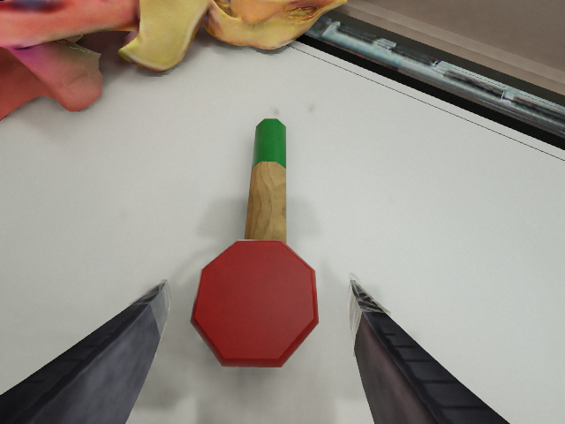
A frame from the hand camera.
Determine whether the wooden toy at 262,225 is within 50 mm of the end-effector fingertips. Yes
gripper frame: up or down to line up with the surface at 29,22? Up
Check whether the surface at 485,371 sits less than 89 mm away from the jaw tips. No
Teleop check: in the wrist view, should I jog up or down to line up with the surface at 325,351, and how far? 63 mm down
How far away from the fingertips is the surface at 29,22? ~205 mm
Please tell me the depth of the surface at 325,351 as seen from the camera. ~139 mm
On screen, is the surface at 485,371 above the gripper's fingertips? No
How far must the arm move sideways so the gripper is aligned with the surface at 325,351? 34 mm to the right
